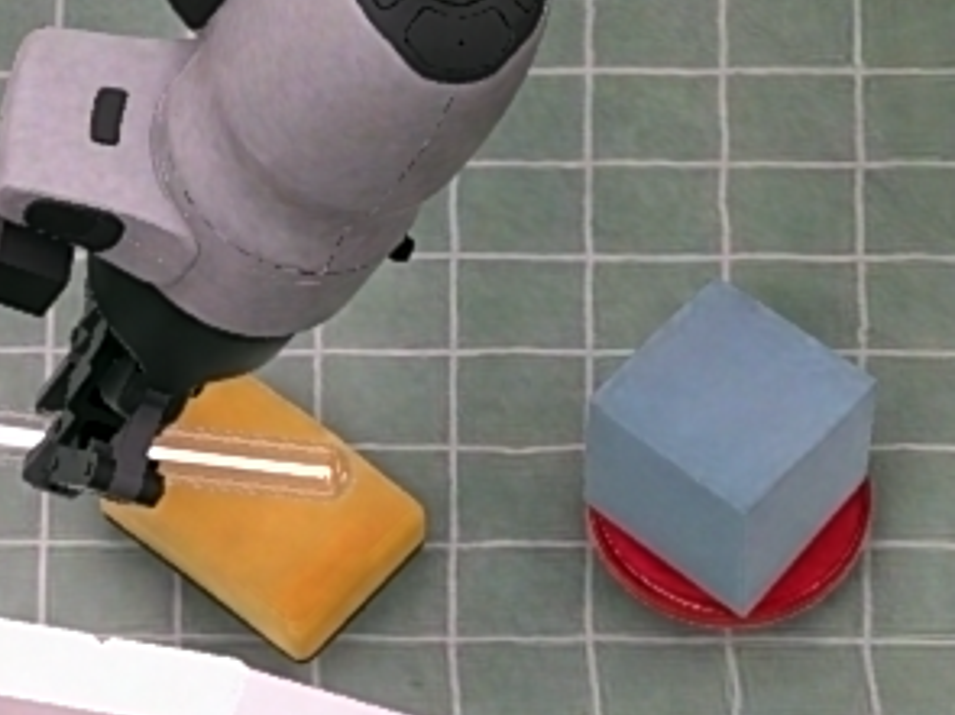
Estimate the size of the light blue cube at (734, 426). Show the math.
Actual span ≈ 9.5 cm
Endpoints: (646, 546), (805, 331)
Span in the image = √((805 - 646)² + (546 - 331)²) = 267 px
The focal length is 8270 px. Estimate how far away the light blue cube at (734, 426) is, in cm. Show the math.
Distance from the camera = focal length · actual span / span in the image = 8270 · 9.5 / 267 = 294.3 cm
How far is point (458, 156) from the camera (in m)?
2.550
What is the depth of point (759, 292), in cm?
292.0
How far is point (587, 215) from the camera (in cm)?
294.0
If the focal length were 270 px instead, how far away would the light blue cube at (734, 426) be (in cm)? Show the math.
Distance from the camera = focal length · actual span / span in the image = 270 · 9.5 / 267 = 9.6 cm
